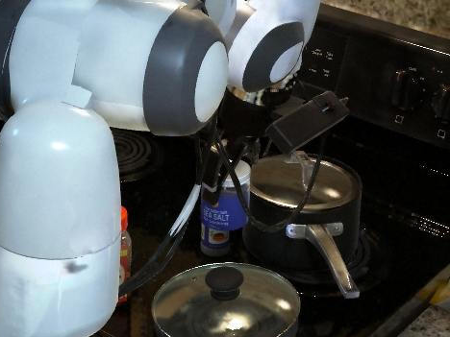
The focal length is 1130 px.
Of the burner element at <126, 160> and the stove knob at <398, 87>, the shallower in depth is the stove knob.
